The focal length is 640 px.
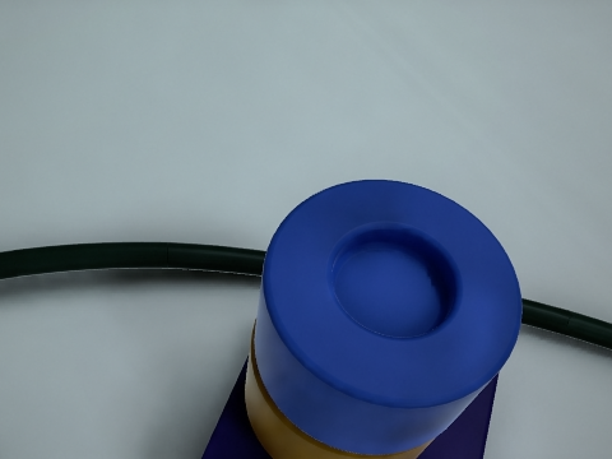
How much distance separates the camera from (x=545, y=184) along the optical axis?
21.0 cm

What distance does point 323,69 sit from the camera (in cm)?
23.0

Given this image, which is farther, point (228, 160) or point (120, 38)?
point (120, 38)

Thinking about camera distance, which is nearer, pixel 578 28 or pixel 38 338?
pixel 38 338

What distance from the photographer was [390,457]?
10.6cm

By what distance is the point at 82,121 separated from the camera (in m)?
0.201

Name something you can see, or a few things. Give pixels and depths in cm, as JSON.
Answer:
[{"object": "blue block", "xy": [412, 279], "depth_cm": 10.3}]

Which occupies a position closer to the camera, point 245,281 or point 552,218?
point 245,281

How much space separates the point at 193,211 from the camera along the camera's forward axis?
186 mm

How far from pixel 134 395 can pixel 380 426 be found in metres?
0.080

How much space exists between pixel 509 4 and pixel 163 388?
211 millimetres

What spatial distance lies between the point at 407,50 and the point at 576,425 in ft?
0.474

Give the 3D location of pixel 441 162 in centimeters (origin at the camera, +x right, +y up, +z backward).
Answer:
(4.4, 2.2, -21.0)

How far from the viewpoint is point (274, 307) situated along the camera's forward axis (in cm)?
9.1

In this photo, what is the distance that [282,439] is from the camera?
0.112 m

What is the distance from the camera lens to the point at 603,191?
211 millimetres

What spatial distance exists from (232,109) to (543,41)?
131 mm

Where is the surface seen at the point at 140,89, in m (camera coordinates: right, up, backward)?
(-0.055, 0.046, -0.213)
